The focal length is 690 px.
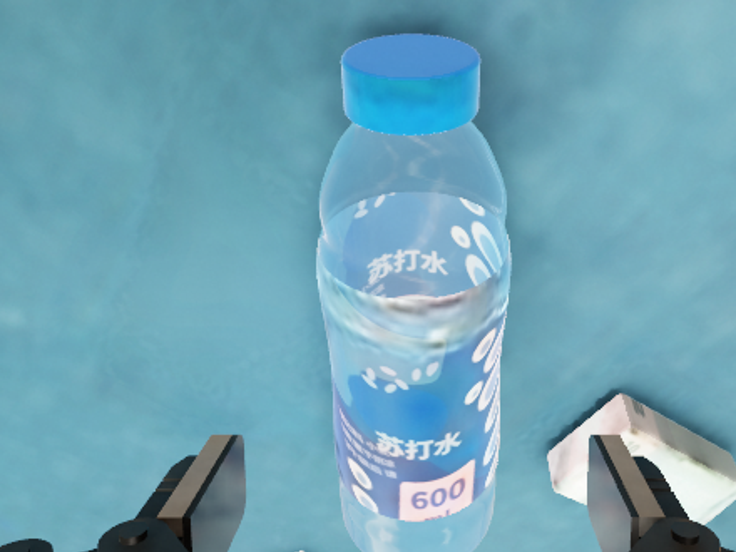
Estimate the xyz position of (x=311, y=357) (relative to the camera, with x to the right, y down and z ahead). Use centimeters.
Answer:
(-2.4, 3.5, 32.2)

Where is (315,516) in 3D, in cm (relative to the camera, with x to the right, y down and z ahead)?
(-2.7, 12.7, 39.3)

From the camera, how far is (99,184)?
275 millimetres

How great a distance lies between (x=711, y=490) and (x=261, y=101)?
270mm

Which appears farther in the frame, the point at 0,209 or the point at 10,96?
the point at 0,209

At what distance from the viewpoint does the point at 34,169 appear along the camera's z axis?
27.3 centimetres

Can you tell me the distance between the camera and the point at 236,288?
0.301 metres

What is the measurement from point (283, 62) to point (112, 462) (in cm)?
23.7

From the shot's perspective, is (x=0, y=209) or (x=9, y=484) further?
(x=9, y=484)

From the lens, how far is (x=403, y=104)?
0.612ft

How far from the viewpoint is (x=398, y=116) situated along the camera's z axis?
0.189 m

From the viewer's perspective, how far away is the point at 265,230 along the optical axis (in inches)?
11.11

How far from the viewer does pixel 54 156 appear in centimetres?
26.9

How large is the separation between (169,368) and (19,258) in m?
0.079

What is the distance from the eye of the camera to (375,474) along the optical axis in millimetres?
266

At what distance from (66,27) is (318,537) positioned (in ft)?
0.958
